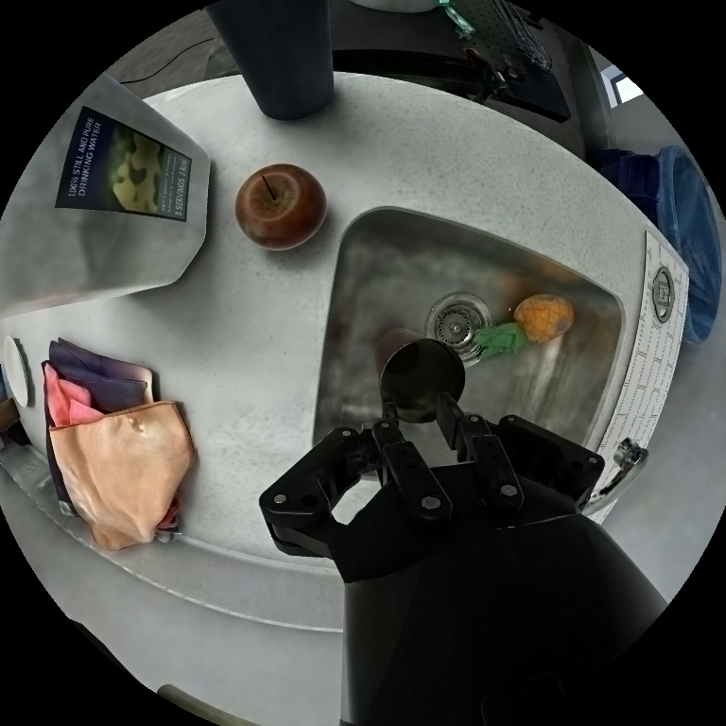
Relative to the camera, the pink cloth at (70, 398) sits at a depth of 19 cm.
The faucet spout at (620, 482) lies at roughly 11 cm from the camera.
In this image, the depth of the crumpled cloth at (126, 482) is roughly 19 cm.
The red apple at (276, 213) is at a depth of 15 cm.
